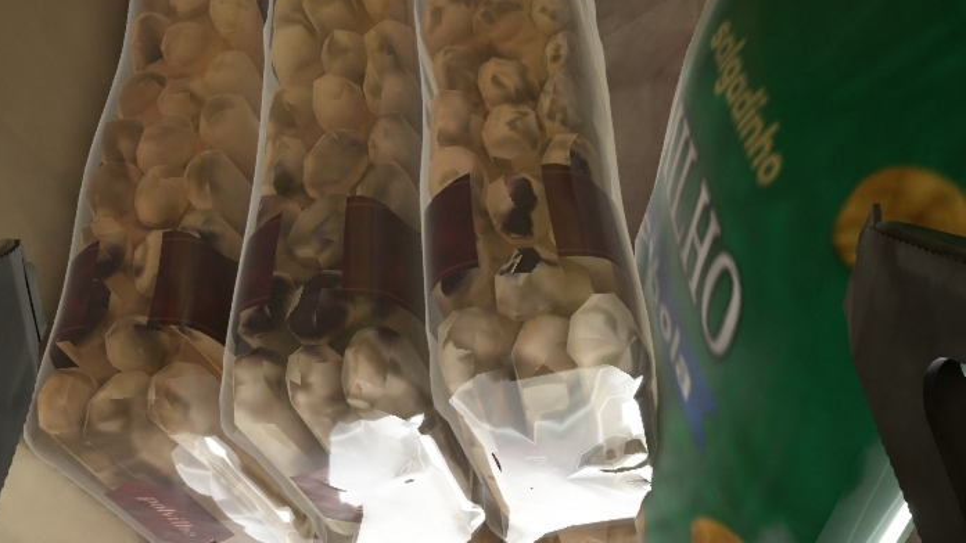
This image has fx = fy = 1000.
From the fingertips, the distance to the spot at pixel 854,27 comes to 124 mm.
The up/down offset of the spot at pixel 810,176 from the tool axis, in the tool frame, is 25 mm down.
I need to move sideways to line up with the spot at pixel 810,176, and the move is 71 mm right.
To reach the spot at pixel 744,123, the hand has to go right.
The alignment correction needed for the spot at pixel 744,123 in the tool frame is 66 mm right and 26 mm down.
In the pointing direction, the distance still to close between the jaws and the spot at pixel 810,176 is 76 mm.
